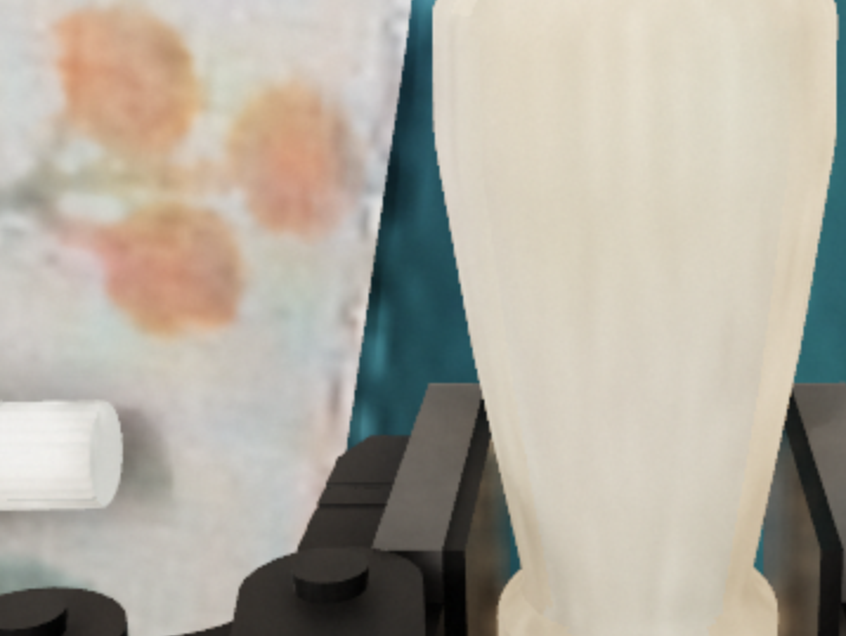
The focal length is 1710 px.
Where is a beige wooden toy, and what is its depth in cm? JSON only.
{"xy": [669, 147], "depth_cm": 11.8}
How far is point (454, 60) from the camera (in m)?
0.123
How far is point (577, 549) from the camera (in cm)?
13.2
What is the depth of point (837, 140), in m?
0.230
